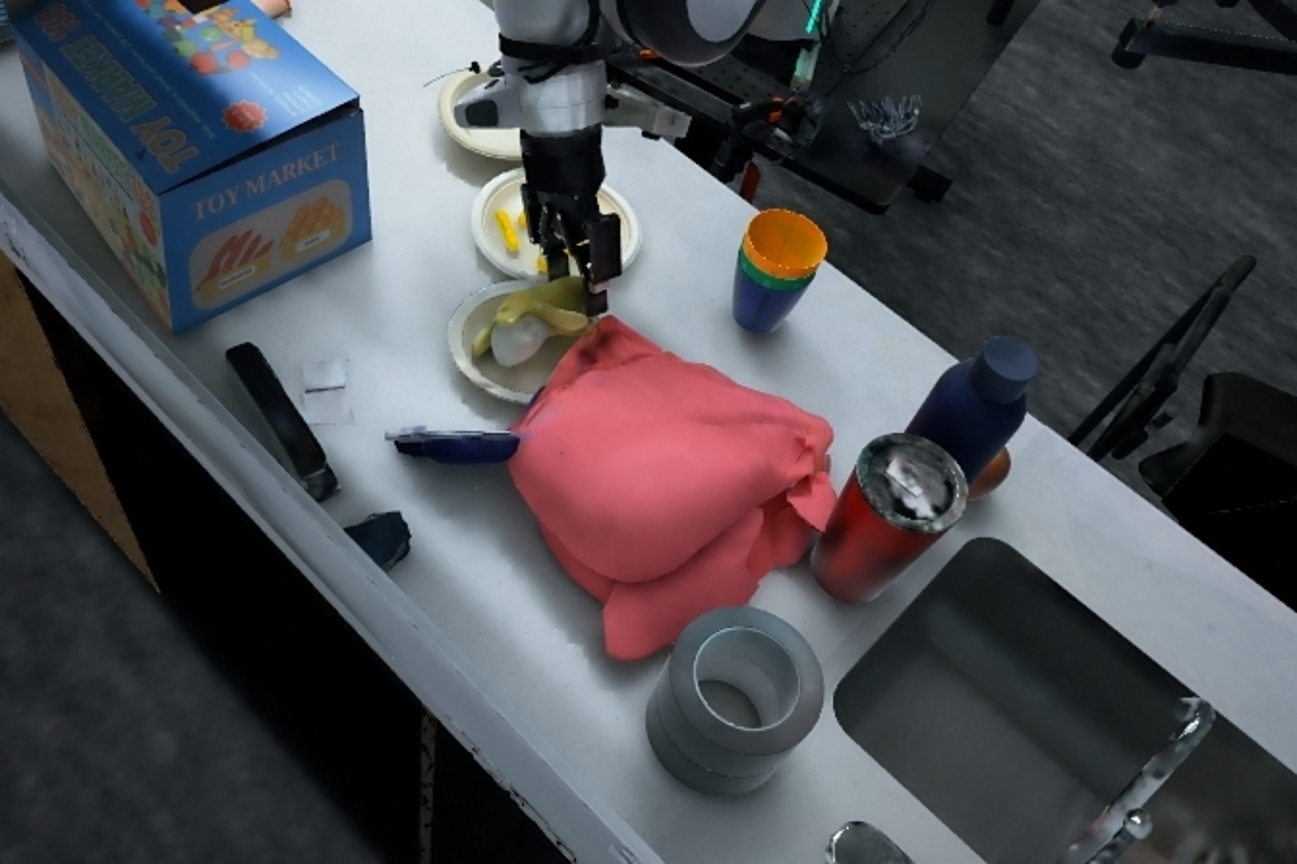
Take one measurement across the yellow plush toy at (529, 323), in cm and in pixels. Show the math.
True span ≈ 5.6 cm
Opposite edges: (516, 292), (539, 345)
Span in the image = √((539 - 516)² + (345 - 292)²) = 58 px
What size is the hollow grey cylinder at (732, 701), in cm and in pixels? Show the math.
True span ≈ 12.3 cm
Opposite edges: (693, 761), (785, 622)
Span in the image = √((785 - 693)² + (761 - 622)²) = 167 px
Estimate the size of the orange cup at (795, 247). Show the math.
True span ≈ 7.9 cm
Opposite edges: (746, 231), (823, 257)
Span in the image = √((823 - 746)² + (257 - 231)²) = 81 px
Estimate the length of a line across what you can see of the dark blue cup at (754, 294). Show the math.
True span ≈ 6.4 cm
Opposite edges: (732, 287), (794, 307)
Span in the image = √((794 - 732)² + (307 - 287)²) = 65 px
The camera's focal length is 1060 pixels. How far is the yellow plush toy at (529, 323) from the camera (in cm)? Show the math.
Depth = focal length · true span / span in the image = 1060 · 5.6 / 58 = 102.3 cm
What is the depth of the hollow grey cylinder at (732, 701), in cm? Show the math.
Depth = focal length · true span / span in the image = 1060 · 12.3 / 167 = 78.1 cm
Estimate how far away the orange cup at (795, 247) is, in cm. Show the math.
Depth = focal length · true span / span in the image = 1060 · 7.9 / 81 = 103.4 cm
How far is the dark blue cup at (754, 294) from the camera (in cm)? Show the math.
Depth = focal length · true span / span in the image = 1060 · 6.4 / 65 = 104.4 cm
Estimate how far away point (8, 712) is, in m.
1.630
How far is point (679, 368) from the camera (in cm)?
94.3
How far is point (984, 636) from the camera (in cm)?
108.0
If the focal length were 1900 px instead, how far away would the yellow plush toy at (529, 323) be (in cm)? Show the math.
Depth = focal length · true span / span in the image = 1900 · 5.6 / 58 = 183.4 cm
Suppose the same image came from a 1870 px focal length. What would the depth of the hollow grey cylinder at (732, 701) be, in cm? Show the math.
Depth = focal length · true span / span in the image = 1870 · 12.3 / 167 = 137.7 cm
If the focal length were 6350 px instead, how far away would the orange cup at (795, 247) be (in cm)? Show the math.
Depth = focal length · true span / span in the image = 6350 · 7.9 / 81 = 619.3 cm
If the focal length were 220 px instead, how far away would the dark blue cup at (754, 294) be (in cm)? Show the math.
Depth = focal length · true span / span in the image = 220 · 6.4 / 65 = 21.7 cm
